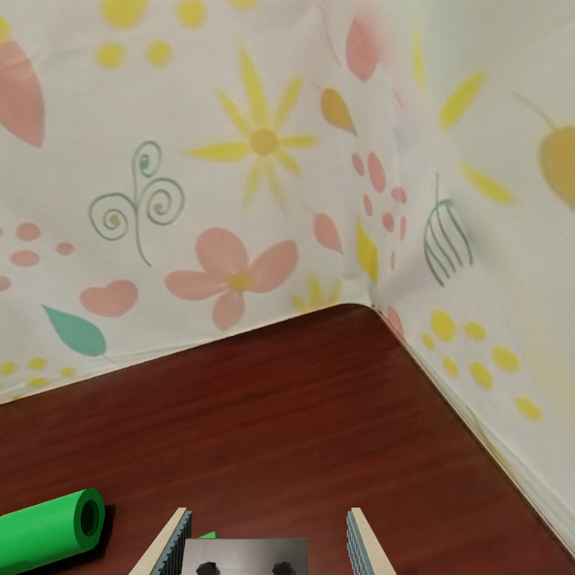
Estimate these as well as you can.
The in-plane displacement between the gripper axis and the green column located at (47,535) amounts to 0.17 meters to the left and 0.05 meters down.
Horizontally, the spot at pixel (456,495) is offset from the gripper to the right.
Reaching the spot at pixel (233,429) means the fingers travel 0.04 meters to the left, 0.00 meters up and 0.15 meters forward.
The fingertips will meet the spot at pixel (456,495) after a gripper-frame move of 0.13 meters to the right, 0.02 meters down and 0.07 meters forward.
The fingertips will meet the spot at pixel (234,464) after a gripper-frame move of 0.04 meters to the left, 0.02 meters down and 0.12 meters forward.
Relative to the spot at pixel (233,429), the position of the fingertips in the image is lower.
